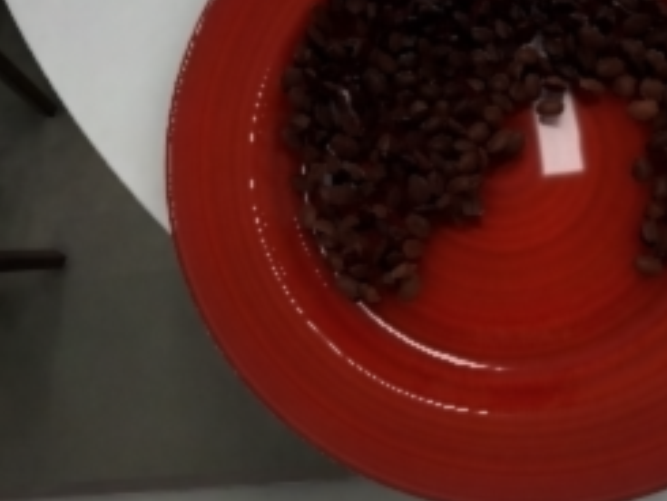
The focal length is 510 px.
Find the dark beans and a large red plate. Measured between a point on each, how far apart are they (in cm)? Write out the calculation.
Dark beans: at (532, 85), depth ≈ 19.5 cm
Large red plate: at (515, 314), depth ≈ 19.6 cm
Gap in the image plane ≈ 8.9 cm
Depth gap = 19.6 − 19.5 = 0.1 cm
Distance = √(gap in the image plane² + depth gap²) = √(8.9² + 0.1²) = 8.9 cm
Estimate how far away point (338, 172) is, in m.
0.203
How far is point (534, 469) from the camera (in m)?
0.174
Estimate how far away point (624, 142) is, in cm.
19.6
